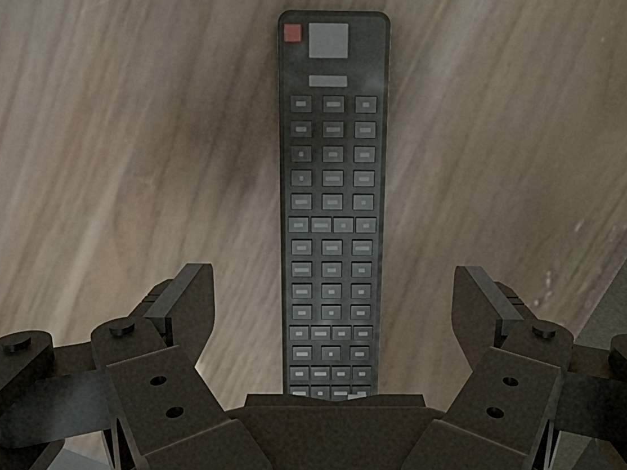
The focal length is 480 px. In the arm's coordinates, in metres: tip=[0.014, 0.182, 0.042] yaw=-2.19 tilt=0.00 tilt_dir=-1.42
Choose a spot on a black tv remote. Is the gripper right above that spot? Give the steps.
Black tv remote: at (339, 126)
Spot straight below the gripper: (333, 249)
Gap right in the picture ≈ 0.002 m
Gap up in the picture ≈ 0.048 m
Picture right, in the arm's axes = (cos(yaw), sin(yaw)) = (cos(-2.19), sin(-2.19)) = (-0.580, -0.814)
Picture up, in the arm's axes = (-sin(yaw), cos(yaw)) = (0.814, -0.580)
Move = gap right · picture right + gap up · picture up = 0.002 · (-0.580, -0.814) + 0.048 · (0.814, -0.580) = (0.038, -0.029) m
Target = tip + move = (0.014, 0.182) + (0.038, -0.029) = (0.052, 0.153) m
Length of the move = √(0.038² + (-0.029)²) = 0.048 m
Lined up (within 0.02 m)? 0.048 ≥ 0.02, so no
